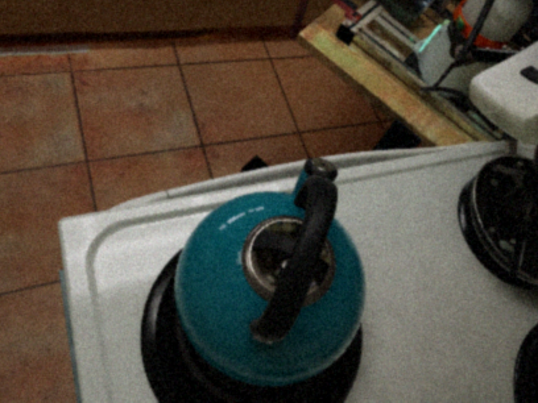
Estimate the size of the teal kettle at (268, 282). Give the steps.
Actual span ~ 18.9 cm
Endpoints: (244, 195), (296, 381)
Apparent span = sqrt((296 - 244)**2 + (381 - 195)**2) = 193 px
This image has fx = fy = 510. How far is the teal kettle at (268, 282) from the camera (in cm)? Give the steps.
Depth = focal length * actual span / apparent span = 510 * 18.9 / 193 = 49.9 cm
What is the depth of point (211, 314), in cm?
46.9
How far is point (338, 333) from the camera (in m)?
0.496
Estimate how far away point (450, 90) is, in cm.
43.0
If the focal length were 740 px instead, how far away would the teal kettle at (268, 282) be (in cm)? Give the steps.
Depth = focal length * actual span / apparent span = 740 * 18.9 / 193 = 72.5 cm
